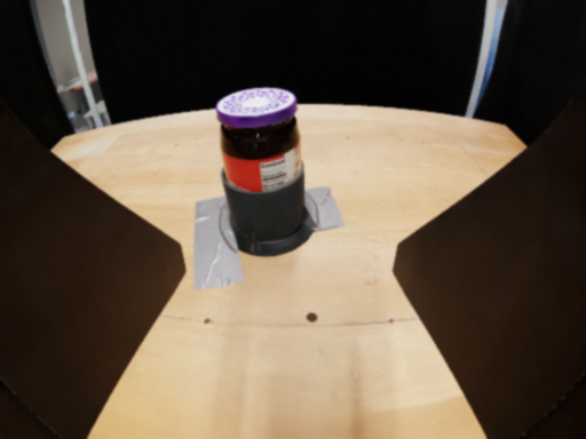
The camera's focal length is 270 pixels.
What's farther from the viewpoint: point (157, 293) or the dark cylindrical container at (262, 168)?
the dark cylindrical container at (262, 168)
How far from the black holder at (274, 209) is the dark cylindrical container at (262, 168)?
0.044 m
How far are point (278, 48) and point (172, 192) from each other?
0.506 m
